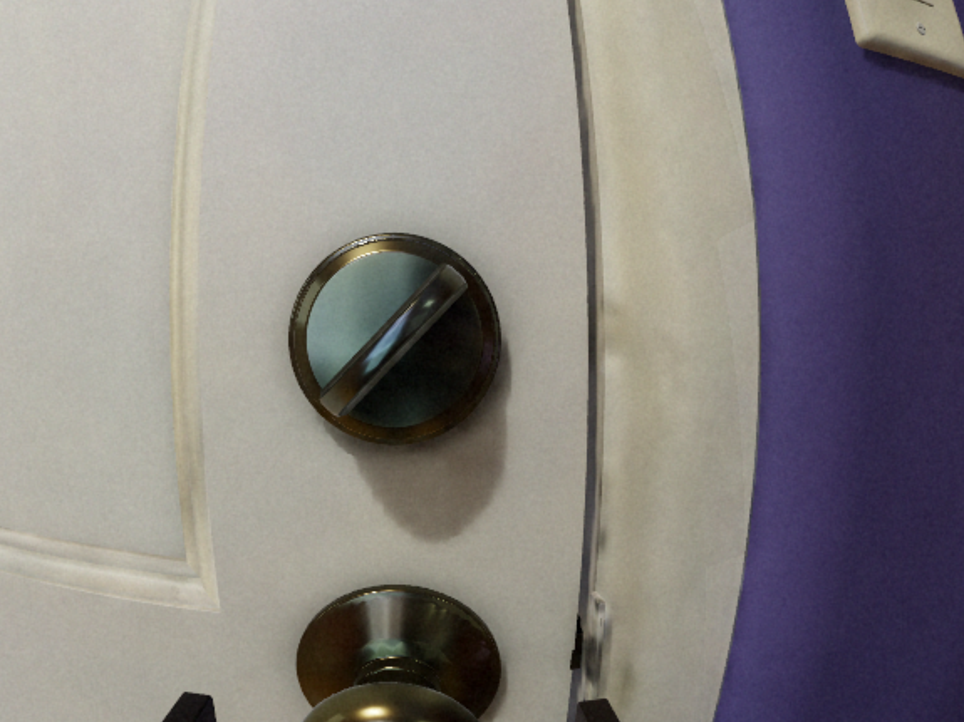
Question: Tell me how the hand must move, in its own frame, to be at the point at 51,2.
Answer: 15.0 cm left, 23.5 cm up, 5.1 cm forward

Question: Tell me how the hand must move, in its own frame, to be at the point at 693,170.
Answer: 9.0 cm right, 14.6 cm up, 2.9 cm forward

